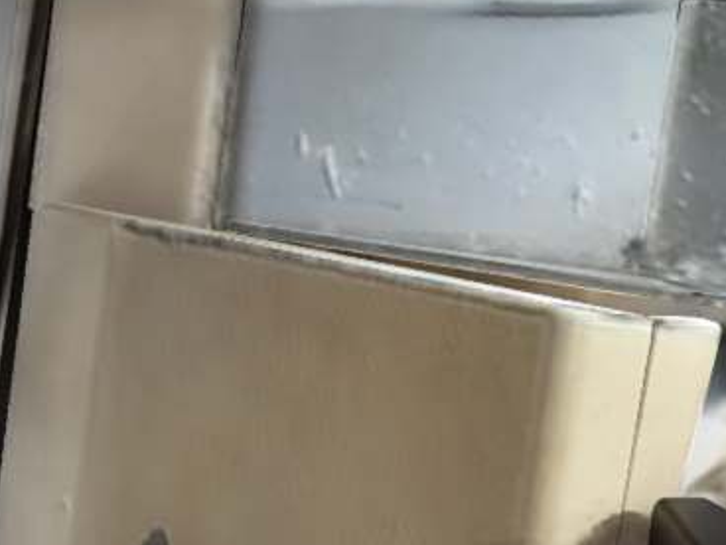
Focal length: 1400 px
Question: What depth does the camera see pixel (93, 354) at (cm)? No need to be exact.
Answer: I'd say 16 cm.

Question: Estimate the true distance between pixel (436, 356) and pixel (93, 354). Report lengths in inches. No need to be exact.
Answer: About 2 in apart.

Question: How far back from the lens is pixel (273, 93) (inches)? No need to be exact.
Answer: That's 7 in.

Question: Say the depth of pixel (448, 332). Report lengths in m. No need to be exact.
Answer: It's 0.12 m away.

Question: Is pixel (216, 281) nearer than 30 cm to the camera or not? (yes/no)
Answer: Yes.

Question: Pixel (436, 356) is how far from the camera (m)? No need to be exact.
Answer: Maybe 0.12 m.

